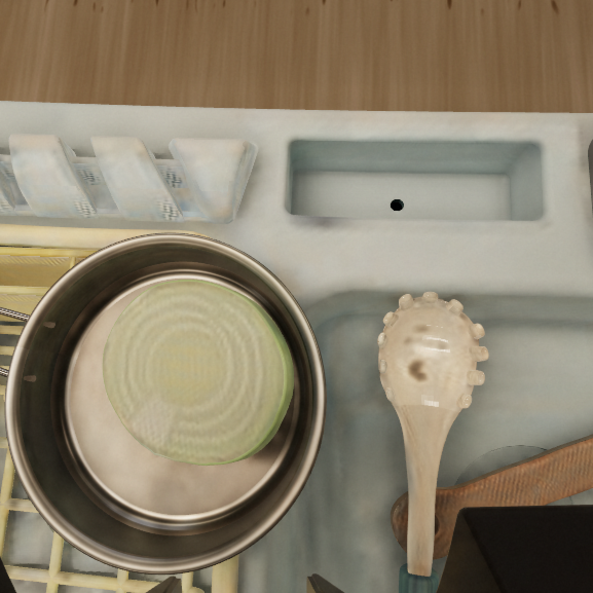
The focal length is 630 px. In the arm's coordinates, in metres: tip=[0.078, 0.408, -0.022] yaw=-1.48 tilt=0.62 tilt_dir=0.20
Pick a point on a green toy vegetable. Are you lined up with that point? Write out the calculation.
Green toy vegetable: pixel (232, 400)
Going straight down, the gripper lands at: (261, 525)
Gap right in the image ~ -0.004 m
Gap up in the image ~ 0.042 m
Image right, in the arm's axes = (cos(yaw), sin(yaw)) = (cos(-1.48), sin(-1.48)) = (0.091, -0.996)
Image up, in the arm's axes = (-sin(yaw), cos(yaw)) = (0.996, 0.091)
Move = gap right * image right + gap up * image up = -0.004 * (0.091, -0.996) + 0.042 * (0.996, 0.091) = (0.041, 0.008) m
New position = tip + move = (0.078, 0.408) + (0.041, 0.008) = (0.119, 0.416) m
Distance to move = sqrt(0.041**2 + 0.008**2) = 0.042 m
Lined up (within 0.02 m)? 0.042 >= 0.02, so no
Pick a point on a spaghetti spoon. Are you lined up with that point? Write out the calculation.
Spaghetti spoon: pixel (424, 337)
Going straight down, the gripper lands at: (261, 525)
Gap right in the image ~ 0.064 m
Gap up in the image ~ 0.061 m
Image right, in the arm's axes = (cos(yaw), sin(yaw)) = (cos(-1.48), sin(-1.48)) = (0.091, -0.996)
Image up, in the arm's axes = (-sin(yaw), cos(yaw)) = (0.996, 0.091)
Move = gap right * image right + gap up * image up = 0.064 * (0.091, -0.996) + 0.061 * (0.996, 0.091) = (0.067, -0.058) m
New position = tip + move = (0.078, 0.408) + (0.067, -0.058) = (0.145, 0.350) m
Distance to move = sqrt(0.067**2 + (-0.058)**2) = 0.089 m
Lined up (within 0.02 m)? 0.089 >= 0.02, so no
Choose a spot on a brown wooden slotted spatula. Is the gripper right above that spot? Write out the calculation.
Brown wooden slotted spatula: pixel (561, 474)
Going straight down, the gripper lands at: (261, 525)
Gap right in the image ~ 0.116 m
Gap up in the image ~ 0.008 m
Image right, in the arm's axes = (cos(yaw), sin(yaw)) = (cos(-1.48), sin(-1.48)) = (0.091, -0.996)
Image up, in the arm's axes = (-sin(yaw), cos(yaw)) = (0.996, 0.091)
Move = gap right * image right + gap up * image up = 0.116 * (0.091, -0.996) + 0.008 * (0.996, 0.091) = (0.019, -0.115) m
New position = tip + move = (0.078, 0.408) + (0.019, -0.115) = (0.097, 0.293) m
Distance to move = sqrt(0.019**2 + (-0.115)**2) = 0.117 m
Lined up (within 0.02 m)? 0.117 >= 0.02, so no
